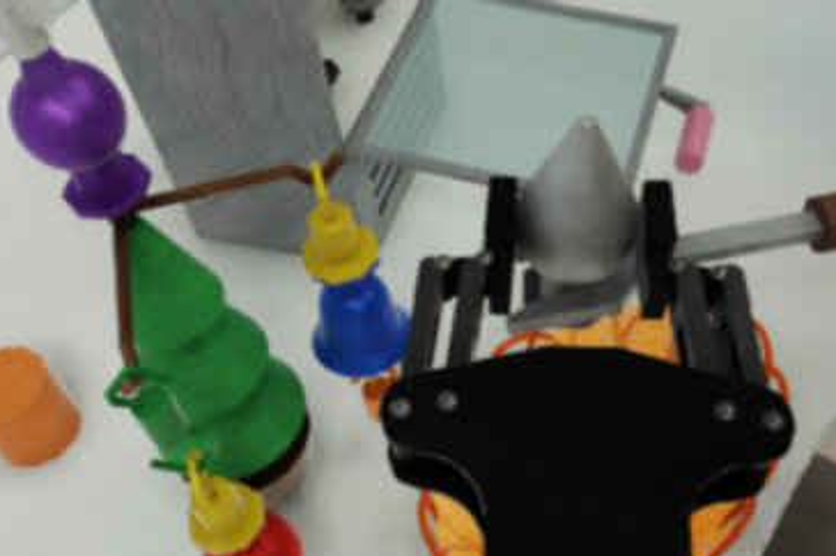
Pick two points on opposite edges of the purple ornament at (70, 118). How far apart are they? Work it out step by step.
Physical size ~ 5.1 cm
Endpoints: (31, 59), (130, 208)
Size in pixels = sqrt((130 - 31)**2 + (208 - 59)**2) = 179 px
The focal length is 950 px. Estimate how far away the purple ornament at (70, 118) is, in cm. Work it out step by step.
Distance from the camera = focal length * physical size / size in pixels = 950 * 5.1 / 179 = 27.1 cm
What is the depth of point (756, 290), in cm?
47.3
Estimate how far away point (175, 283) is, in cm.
32.5
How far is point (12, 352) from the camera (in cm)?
44.4
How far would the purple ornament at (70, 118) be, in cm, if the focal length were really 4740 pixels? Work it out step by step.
Distance from the camera = focal length * physical size / size in pixels = 4740 * 5.1 / 179 = 135.1 cm
